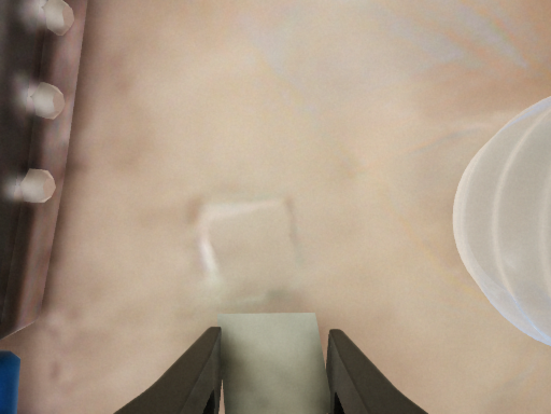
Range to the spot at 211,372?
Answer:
Somewhere near 3.6 inches.
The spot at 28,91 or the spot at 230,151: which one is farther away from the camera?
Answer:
The spot at 230,151 sits farther back.
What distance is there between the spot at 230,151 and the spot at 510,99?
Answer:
They're about 3.8 inches apart.
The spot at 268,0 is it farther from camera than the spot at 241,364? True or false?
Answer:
True.
